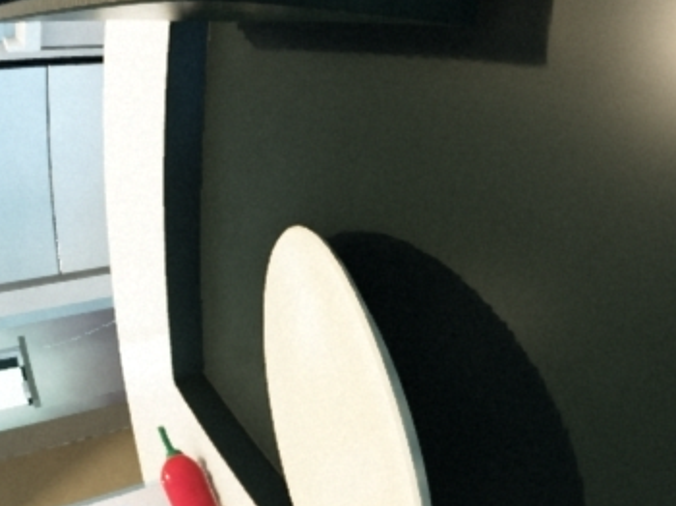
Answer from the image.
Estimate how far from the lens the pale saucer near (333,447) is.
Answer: Approx. 15 cm.
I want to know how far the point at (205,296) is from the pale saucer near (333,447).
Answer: Approx. 12 cm.
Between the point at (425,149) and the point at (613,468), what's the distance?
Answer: Approx. 8 cm.
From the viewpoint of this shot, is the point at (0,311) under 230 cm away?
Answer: Yep.
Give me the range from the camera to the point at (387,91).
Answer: Approx. 12 cm.
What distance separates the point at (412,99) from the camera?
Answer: Approx. 12 cm.
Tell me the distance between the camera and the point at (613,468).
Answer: Approx. 9 cm.
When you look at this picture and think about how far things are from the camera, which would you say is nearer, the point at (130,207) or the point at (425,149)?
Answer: The point at (425,149).
